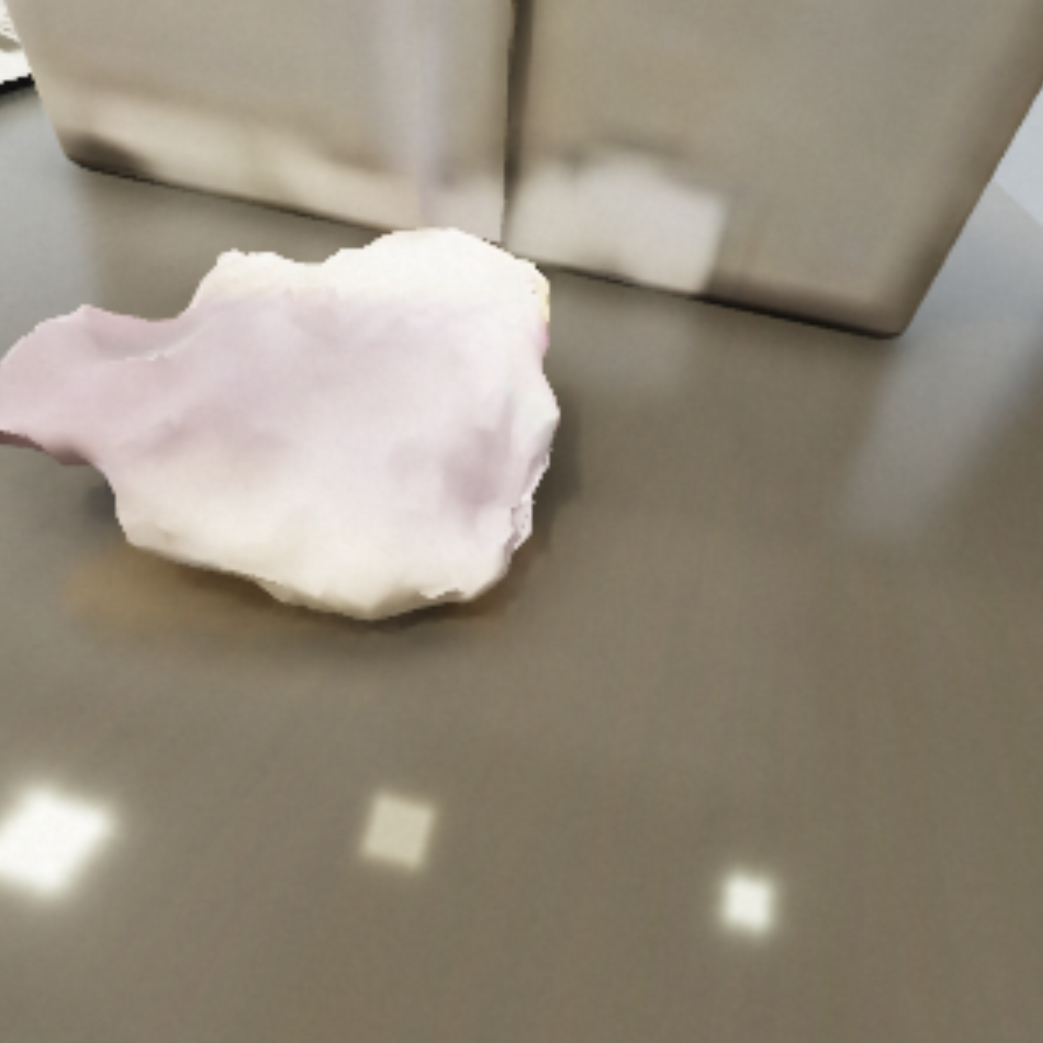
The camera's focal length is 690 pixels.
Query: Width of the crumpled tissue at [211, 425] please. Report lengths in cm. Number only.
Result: 5.7
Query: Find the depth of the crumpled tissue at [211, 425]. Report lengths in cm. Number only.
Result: 7.2
